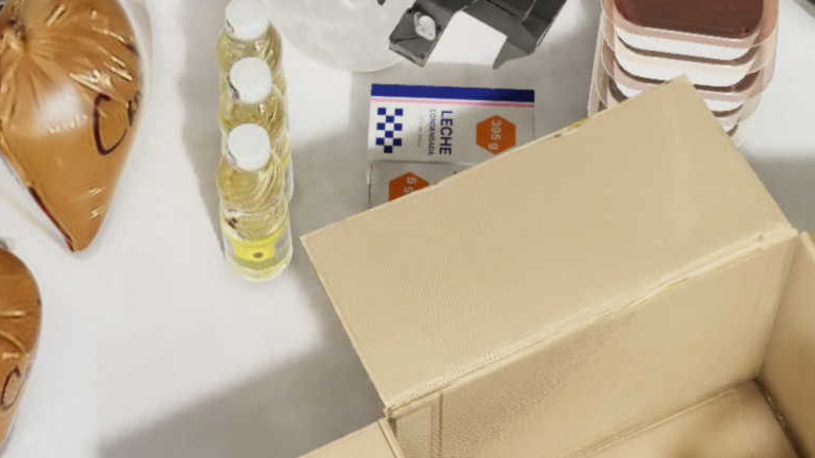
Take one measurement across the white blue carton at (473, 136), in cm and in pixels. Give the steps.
Real span: about 11.7 cm
Edges: (368, 133), (534, 138)
Span in the image = sqrt((534 - 368)^2 + (138 - 133)^2) = 166 px
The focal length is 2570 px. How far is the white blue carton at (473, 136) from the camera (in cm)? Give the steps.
Distance from the camera = focal length * real span / span in the image = 2570 * 11.7 / 166 = 181.1 cm
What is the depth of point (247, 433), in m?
1.76
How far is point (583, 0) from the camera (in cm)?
195.9
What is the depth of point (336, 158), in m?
1.88
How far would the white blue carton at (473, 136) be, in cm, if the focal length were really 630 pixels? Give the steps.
Distance from the camera = focal length * real span / span in the image = 630 * 11.7 / 166 = 44.4 cm
